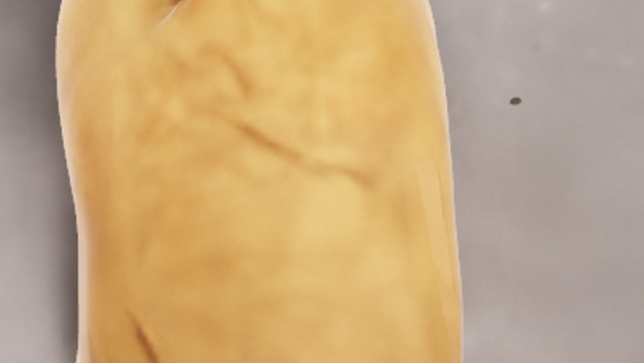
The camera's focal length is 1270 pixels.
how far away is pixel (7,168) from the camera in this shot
Approx. 7.3 inches
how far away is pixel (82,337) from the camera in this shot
Approx. 5.6 inches
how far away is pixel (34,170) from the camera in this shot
Approx. 7.3 inches
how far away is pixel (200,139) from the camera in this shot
Approx. 5.3 inches
